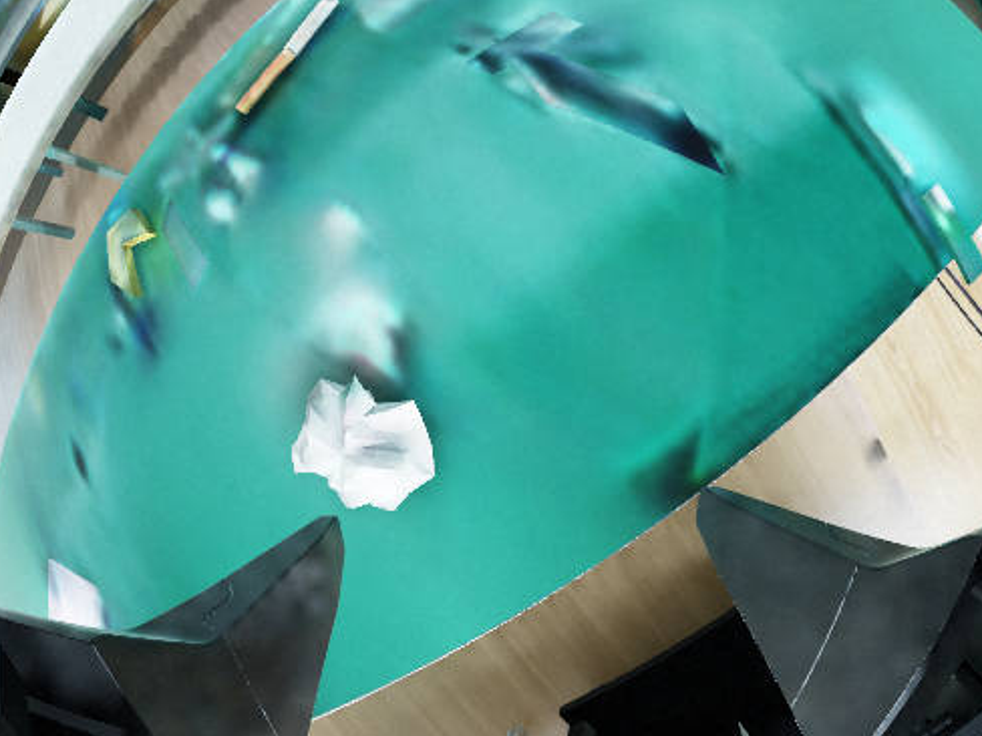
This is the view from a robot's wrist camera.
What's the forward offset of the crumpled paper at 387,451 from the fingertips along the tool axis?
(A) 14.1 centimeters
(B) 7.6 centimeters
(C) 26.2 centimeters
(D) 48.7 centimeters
(A)
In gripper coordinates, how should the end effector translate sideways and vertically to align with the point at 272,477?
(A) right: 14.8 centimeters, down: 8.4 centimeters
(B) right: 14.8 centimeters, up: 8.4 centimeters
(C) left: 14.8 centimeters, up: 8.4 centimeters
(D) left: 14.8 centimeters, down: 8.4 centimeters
(D)
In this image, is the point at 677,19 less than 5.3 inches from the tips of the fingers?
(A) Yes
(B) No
(B)
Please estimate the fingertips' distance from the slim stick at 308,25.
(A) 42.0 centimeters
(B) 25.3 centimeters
(A)
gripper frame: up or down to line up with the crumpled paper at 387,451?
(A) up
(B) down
(B)
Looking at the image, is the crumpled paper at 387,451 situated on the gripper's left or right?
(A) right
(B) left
(B)
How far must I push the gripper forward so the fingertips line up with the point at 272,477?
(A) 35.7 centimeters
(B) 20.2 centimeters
(B)
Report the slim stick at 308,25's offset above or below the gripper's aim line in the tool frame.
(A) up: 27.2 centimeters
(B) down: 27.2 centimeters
(A)
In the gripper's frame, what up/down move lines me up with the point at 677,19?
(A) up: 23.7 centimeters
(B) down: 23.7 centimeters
(A)
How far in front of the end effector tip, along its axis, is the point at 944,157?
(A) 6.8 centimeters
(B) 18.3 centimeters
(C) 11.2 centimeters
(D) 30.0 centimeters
(C)
